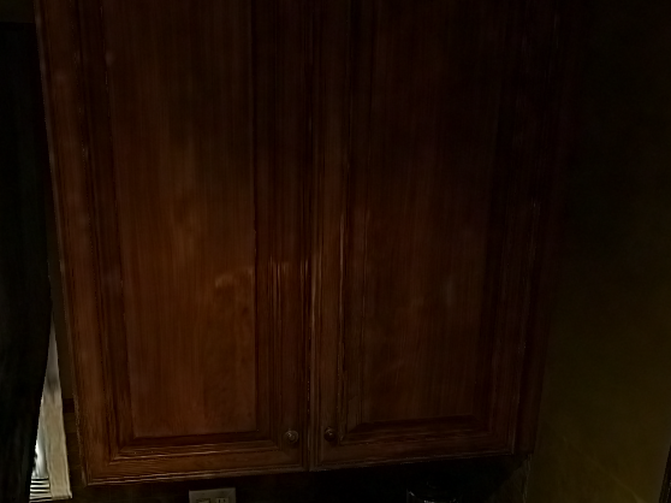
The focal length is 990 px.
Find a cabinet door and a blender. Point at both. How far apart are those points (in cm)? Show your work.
Cabinet door: pixel (423, 253), depth ≈ 190.5 cm
Blender: pixel (437, 490), depth ≈ 242.8 cm
Gap across the image ≈ 50.6 cm
Depth gap = 242.8 - 190.5 = 52.3 cm
Straight-line distance = √(gap across the image² + depth gap²) = √(50.6² + 52.3²) = 72.8 cm
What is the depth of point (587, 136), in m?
1.84
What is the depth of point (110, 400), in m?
1.89
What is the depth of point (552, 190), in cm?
193.1
